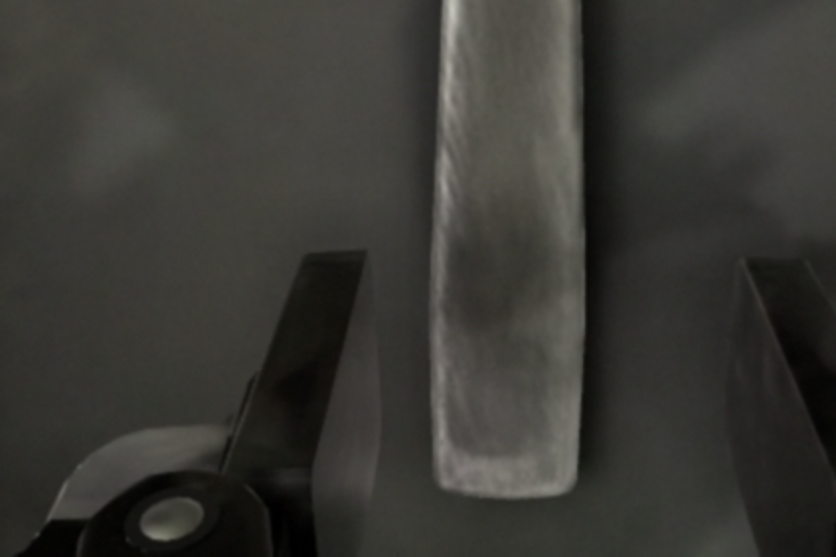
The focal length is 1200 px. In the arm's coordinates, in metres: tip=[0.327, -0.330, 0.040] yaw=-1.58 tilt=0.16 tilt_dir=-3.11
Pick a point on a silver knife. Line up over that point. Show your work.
Silver knife: at (489, 111)
Where the gripper would land: (547, 264)
Gap right in the image ≈ -0.006 m
Gap up in the image ≈ 0.019 m
Image right, in the arm's axes = (cos(yaw), sin(yaw)) = (cos(-1.58), sin(-1.58)) = (-0.009, -1.000)
Image up, in the arm's axes = (-sin(yaw), cos(yaw)) = (1.000, -0.009)
Move = gap right · image right + gap up · image up = -0.006 · (-0.009, -1.000) + 0.019 · (1.000, -0.009) = (0.019, 0.006) m
Goal = tip + move = (0.327, -0.330) + (0.019, 0.006) = (0.346, -0.324) m
Distance to move = √(0.019² + 0.006²) = 0.01992 m
Lined up before the move (within 0.02 m)? 0.01992 < 0.02, so yes
